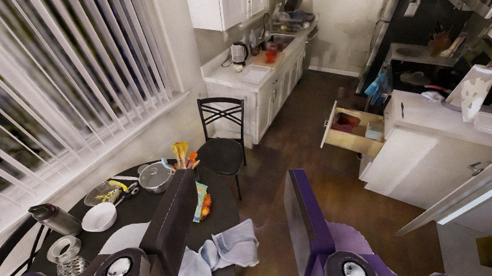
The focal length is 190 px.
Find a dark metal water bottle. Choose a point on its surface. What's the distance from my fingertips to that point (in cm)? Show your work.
Where the fingertips would meet: pixel (241, 182), depth ≈ 9.3 cm
Dark metal water bottle: pixel (41, 211), depth ≈ 89.2 cm
Forward = object depth - fingertip depth = 89.2 - 9.3 = 79.9 cm
Right of the fingertips ≈ -95.6 cm
Down from the fingertips ≈ 32.5 cm
Distance = √(forward² + right² + down²) = √(79.9² + (-95.6)² + 32.5²) = 128.8 cm
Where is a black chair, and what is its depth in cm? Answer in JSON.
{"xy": [231, 154], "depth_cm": 177.1}
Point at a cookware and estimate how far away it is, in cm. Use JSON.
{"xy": [157, 176], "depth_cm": 118.0}
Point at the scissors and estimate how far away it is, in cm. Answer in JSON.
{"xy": [131, 186], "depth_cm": 124.7}
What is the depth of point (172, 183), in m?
0.08
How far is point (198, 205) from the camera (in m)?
1.08
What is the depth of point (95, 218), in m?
1.09
